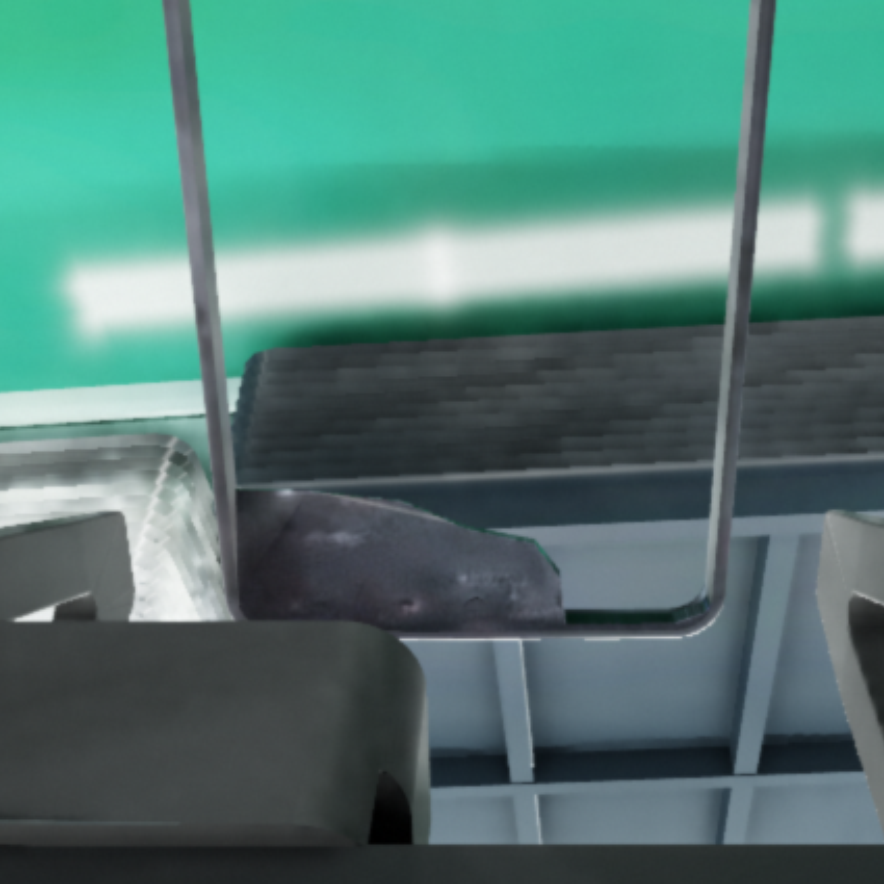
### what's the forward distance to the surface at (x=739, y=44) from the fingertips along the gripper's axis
Around 9.6 in to go.

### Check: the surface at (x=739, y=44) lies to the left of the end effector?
No

